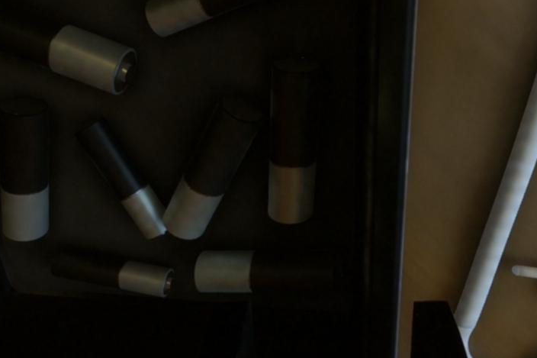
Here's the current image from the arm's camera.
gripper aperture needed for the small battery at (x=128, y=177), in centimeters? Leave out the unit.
1.0
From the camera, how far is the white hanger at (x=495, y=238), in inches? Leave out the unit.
7.1
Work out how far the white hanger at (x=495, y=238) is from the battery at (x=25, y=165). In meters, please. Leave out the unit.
0.152
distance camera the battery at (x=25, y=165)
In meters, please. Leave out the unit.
0.184
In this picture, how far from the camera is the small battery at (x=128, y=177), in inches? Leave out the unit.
7.3
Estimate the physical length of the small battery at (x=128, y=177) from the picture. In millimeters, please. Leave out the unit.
43
